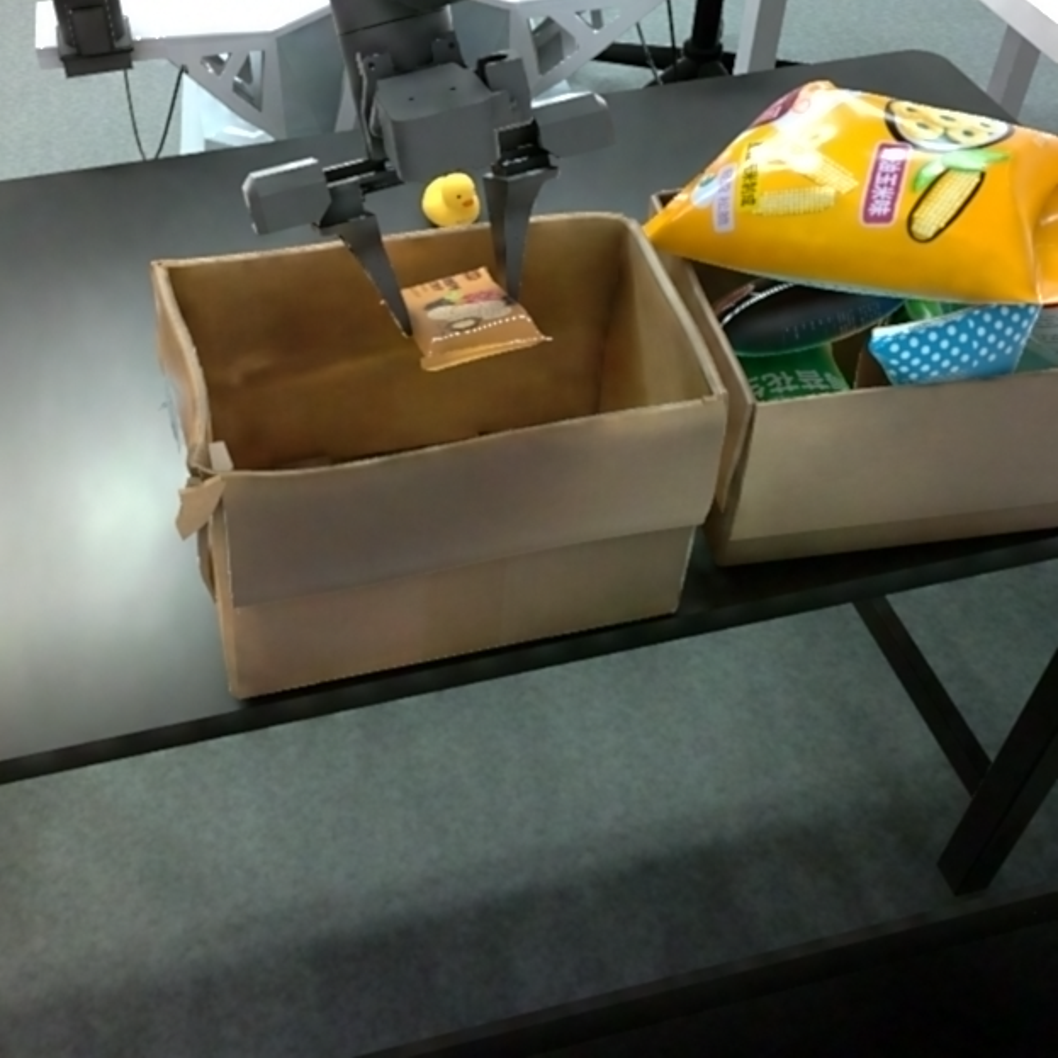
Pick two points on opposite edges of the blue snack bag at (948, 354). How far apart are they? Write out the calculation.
Physical size ≈ 3.7 cm
Edges: (945, 315), (951, 380)
Size in the image = √((951 - 945)² + (380 - 315)²) = 65 px
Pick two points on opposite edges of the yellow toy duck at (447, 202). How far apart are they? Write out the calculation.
Physical size ≈ 4.6 cm
Edges: (424, 209), (475, 195)
Size in the image = √((475 - 424)² + (209 - 195)²) = 53 px
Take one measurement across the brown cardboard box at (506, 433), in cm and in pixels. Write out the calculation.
Physical size ≈ 27.0 cm
Edges: (186, 481), (728, 401)
Size in the image = √((728 - 186)² + (481 - 401)²) = 548 px
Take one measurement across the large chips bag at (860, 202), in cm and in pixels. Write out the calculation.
Physical size ≈ 11.8 cm
Edges: (845, 290), (880, 96)
Size in the image = √((880 - 845)² + (290 - 96)²) = 197 px
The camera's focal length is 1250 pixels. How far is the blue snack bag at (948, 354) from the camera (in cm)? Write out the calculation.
Distance = focal length · physical size / size in the image = 1250 · 3.7 / 65 = 71.2 cm
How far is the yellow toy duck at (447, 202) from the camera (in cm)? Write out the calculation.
Distance = focal length · physical size / size in the image = 1250 · 4.6 / 53 = 108.5 cm
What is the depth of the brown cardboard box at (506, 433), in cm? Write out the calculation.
Distance = focal length · physical size / size in the image = 1250 · 27.0 / 548 = 61.6 cm
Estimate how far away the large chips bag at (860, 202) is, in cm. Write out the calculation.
Distance = focal length · physical size / size in the image = 1250 · 11.8 / 197 = 74.9 cm
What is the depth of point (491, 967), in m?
1.281
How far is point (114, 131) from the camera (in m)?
2.480
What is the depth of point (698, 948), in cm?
128.9
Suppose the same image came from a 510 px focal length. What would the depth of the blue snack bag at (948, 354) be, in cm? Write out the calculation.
Distance = focal length · physical size / size in the image = 510 · 3.7 / 65 = 29.0 cm
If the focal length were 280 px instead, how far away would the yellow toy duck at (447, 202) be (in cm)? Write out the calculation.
Distance = focal length · physical size / size in the image = 280 · 4.6 / 53 = 24.3 cm
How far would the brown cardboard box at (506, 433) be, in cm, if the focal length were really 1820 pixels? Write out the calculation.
Distance = focal length · physical size / size in the image = 1820 · 27.0 / 548 = 89.7 cm
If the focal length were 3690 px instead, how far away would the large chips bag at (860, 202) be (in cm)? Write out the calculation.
Distance = focal length · physical size / size in the image = 3690 · 11.8 / 197 = 221.0 cm
